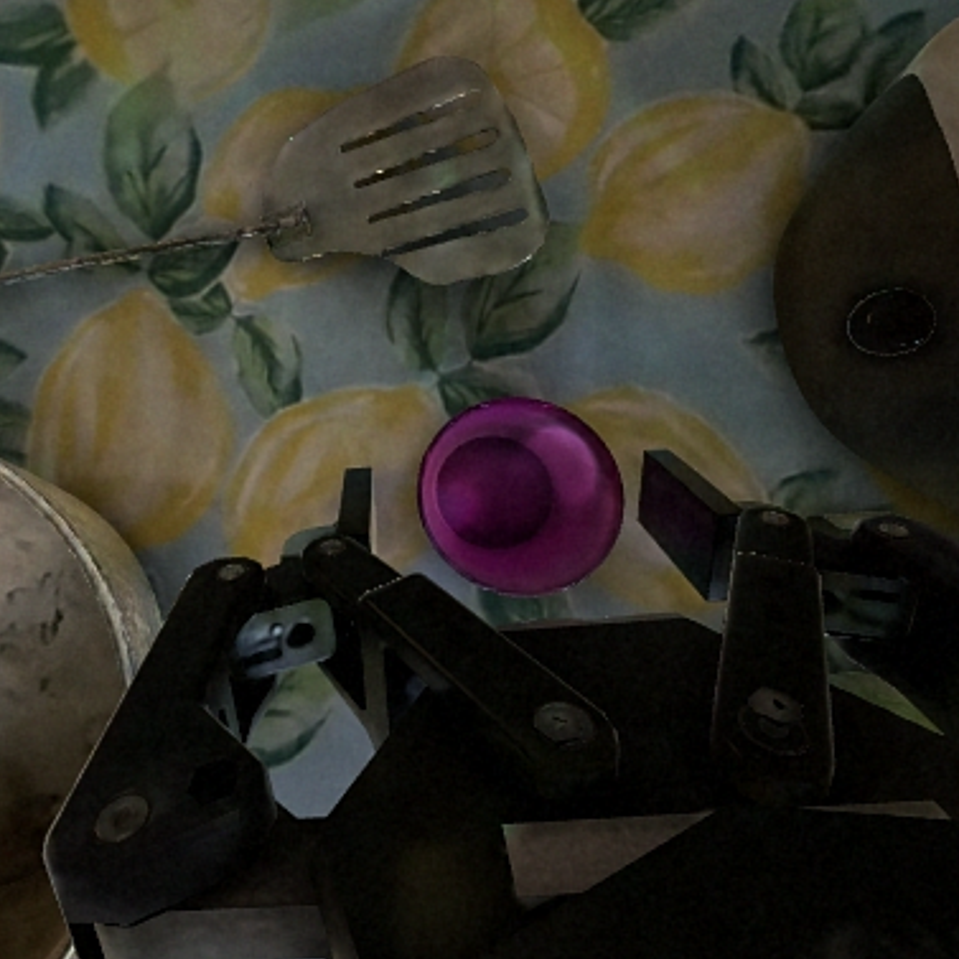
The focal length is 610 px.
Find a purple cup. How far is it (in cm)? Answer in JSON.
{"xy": [502, 492], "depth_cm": 20.2}
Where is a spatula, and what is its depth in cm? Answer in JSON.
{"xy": [316, 174], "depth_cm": 20.0}
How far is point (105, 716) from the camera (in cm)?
19.6
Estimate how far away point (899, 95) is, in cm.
19.5
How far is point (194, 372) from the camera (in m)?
0.209
